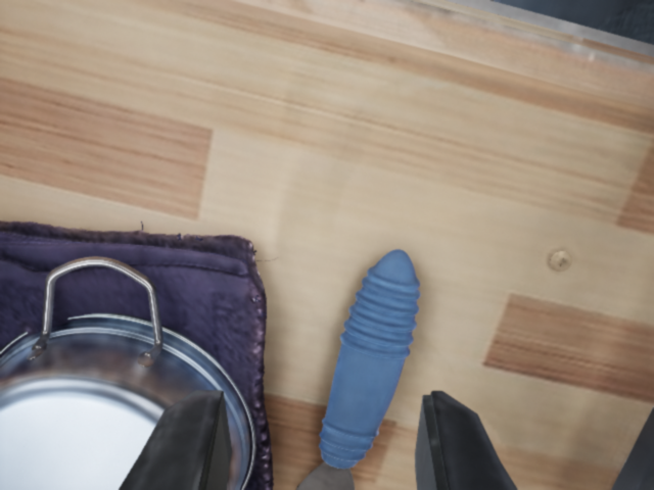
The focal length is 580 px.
- gripper lateral delta to the surface at 410,147: Right: 2.7 cm
- the surface at 571,328 depth: 20.0 cm
- lateral correction for the surface at 122,201: Left: 6.4 cm
- left or right from the fingertips to the surface at 571,328: Right
